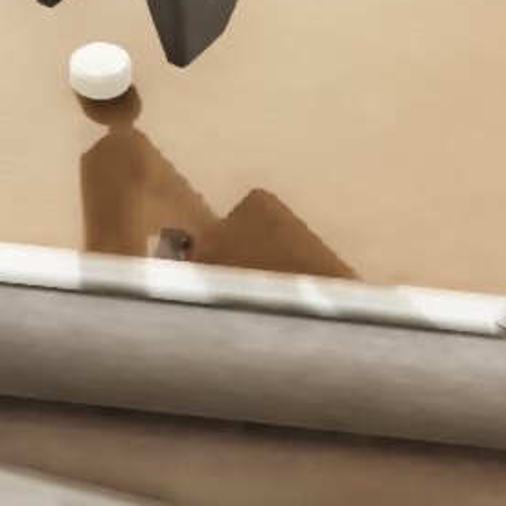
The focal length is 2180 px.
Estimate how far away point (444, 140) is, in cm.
41.2
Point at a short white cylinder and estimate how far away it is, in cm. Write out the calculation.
Pixel: (92, 78)
Edge pixels: (70, 70), (130, 70)
Size in the image = 130 - 70 = 60 px
Actual size ≈ 1.1 cm
Depth = focal length · actual size / size in the image = 2180 · 1.1 / 60 = 40.0 cm
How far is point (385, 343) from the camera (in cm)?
37.4
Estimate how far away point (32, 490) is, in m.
0.38
